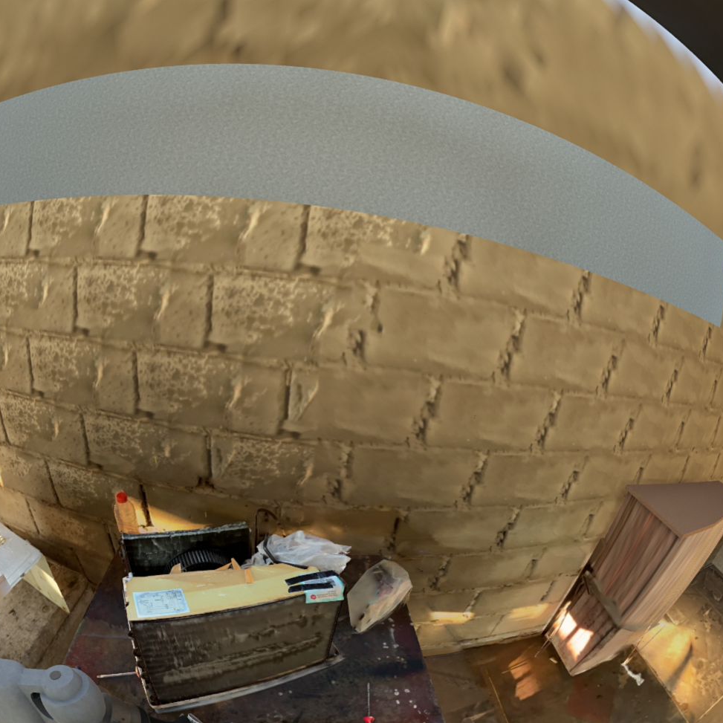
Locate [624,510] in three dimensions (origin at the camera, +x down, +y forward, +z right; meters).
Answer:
(0.588, 1.105, 1.050)

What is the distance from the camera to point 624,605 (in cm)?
94.9

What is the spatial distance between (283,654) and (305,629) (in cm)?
8.5

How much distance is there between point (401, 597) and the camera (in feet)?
2.781

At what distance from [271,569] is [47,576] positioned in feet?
2.727

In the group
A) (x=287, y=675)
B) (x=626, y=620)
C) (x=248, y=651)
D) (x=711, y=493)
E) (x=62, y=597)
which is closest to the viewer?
(x=248, y=651)

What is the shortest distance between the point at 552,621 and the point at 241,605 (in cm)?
171.0

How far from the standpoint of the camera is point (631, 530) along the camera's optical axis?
3.416 feet

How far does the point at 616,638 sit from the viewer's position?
100.2 cm

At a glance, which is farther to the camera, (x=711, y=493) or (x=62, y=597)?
(x=711, y=493)

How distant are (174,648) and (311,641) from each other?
0.297 m

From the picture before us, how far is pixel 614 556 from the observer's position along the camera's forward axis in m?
1.095

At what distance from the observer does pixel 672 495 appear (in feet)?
3.364

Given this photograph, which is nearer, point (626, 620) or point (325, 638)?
point (325, 638)

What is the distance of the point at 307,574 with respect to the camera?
0.607 meters

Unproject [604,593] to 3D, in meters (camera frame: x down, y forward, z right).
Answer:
(0.979, 1.083, 1.032)

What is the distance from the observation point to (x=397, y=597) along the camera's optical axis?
0.844 meters
